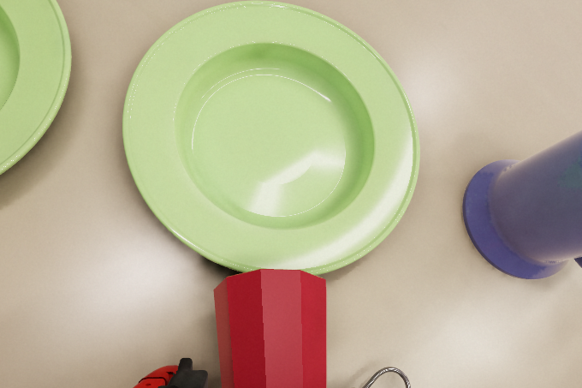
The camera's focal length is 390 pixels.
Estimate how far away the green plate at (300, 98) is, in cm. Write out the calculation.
Physical size ≈ 12.6 cm
Edges: (122, 130), (419, 143)
Apparent size = √((419 - 122)² + (143 - 130)²) = 297 px
Depth = focal length × physical size / apparent size = 390 × 12.6 / 297 = 16.5 cm
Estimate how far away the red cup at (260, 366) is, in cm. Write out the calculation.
Physical size ≈ 3.4 cm
Edges: (220, 367), (326, 365)
Apparent size = √((326 - 220)² + (367 - 365)²) = 106 px
Depth = focal length × physical size / apparent size = 390 × 3.4 / 106 = 12.5 cm
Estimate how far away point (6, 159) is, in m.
0.140
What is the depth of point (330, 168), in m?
0.177
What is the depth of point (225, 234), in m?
0.149
